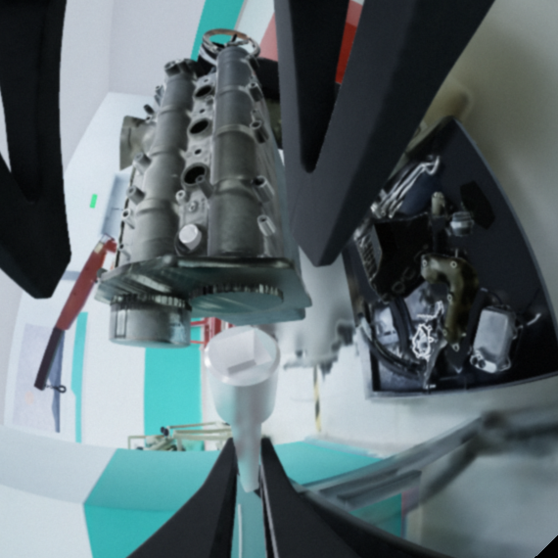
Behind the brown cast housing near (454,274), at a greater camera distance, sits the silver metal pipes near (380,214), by 28.9 centimeters.
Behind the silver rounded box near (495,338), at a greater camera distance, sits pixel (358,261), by 58.3 centimeters.
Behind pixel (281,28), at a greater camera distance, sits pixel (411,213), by 80.5 centimeters.
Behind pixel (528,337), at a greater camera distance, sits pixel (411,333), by 32.6 centimeters.
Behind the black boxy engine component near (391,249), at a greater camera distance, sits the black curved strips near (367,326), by 17.7 centimeters.
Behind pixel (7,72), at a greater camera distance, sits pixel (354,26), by 68.0 centimeters.
